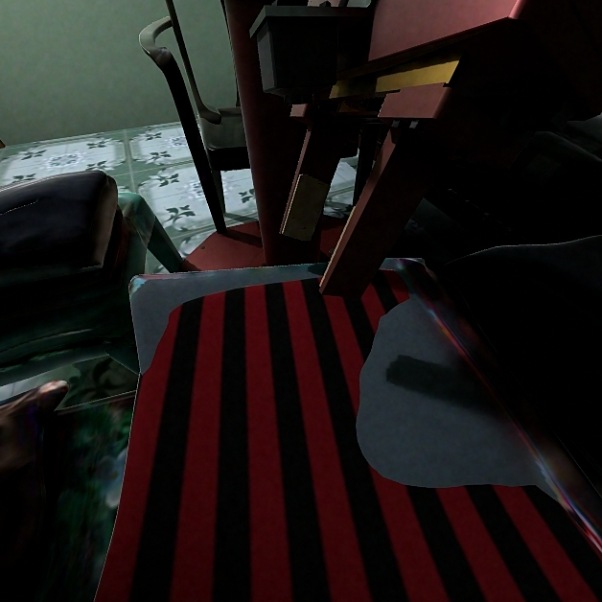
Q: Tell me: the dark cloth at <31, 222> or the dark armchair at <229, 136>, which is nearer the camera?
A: The dark cloth is nearer.
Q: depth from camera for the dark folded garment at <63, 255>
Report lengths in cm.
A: Roughly 28.3 centimetres from the viewpoint.
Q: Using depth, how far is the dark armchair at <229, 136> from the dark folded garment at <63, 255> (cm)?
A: Around 60.4 centimetres.
